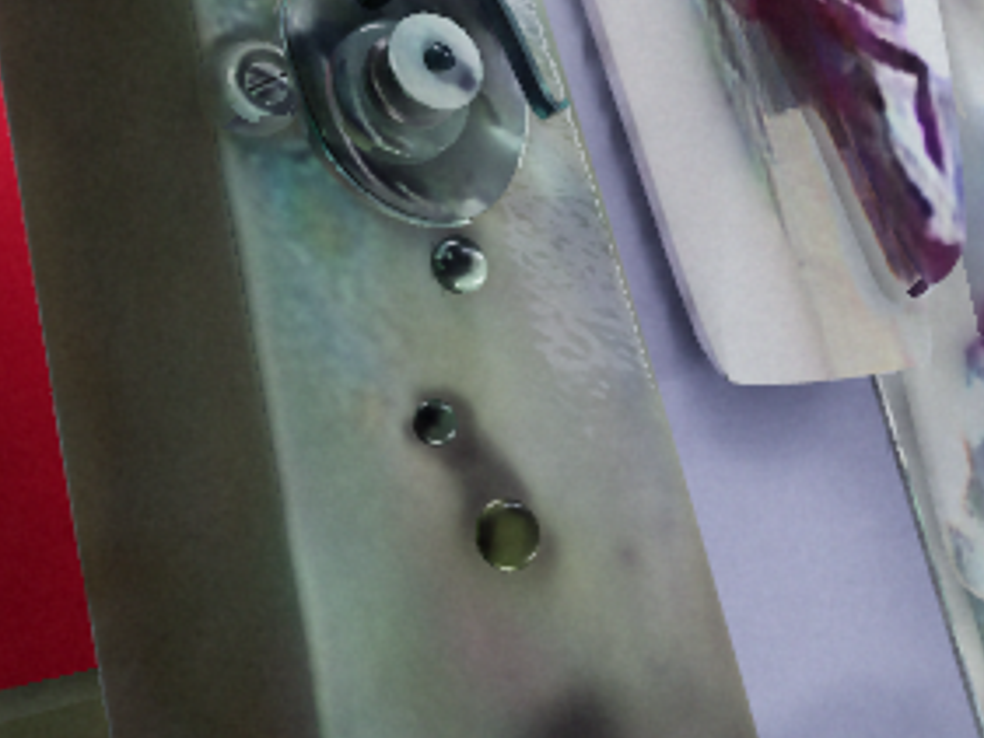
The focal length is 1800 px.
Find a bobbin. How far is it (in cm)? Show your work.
Position in the image: (435, 50)
Endpoints: (376, 111), (466, 35)
Size in the image = sqrt((466 - 376)^2 + (111 - 35)^2) = 118 px
Actual size: about 2.4 cm
Depth = focal length * actual size / size in the image = 1800 * 2.4 / 118 = 36.6 cm
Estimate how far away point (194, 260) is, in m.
0.352
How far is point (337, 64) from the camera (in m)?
0.357
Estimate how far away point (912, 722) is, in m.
0.708
